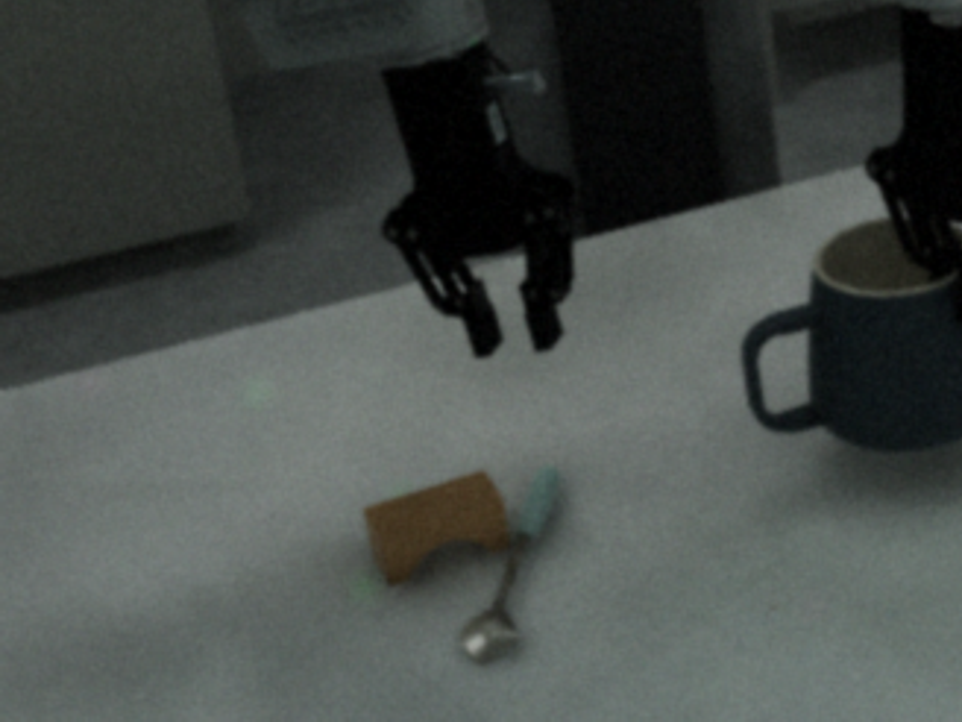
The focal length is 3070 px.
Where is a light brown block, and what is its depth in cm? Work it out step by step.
Position in the image: (479, 512)
Endpoints: (372, 548), (504, 505)
Apparent size = sqrt((504 - 372)**2 + (548 - 505)**2) = 139 px
True size ~ 6.3 cm
Depth = focal length * true size / apparent size = 3070 * 6.3 / 139 = 139.1 cm
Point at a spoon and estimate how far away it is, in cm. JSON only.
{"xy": [476, 632], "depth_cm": 134.9}
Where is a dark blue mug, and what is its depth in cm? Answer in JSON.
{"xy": [910, 333], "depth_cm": 138.3}
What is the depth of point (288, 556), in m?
1.435
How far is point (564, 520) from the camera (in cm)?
143.5
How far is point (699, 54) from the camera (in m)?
1.871
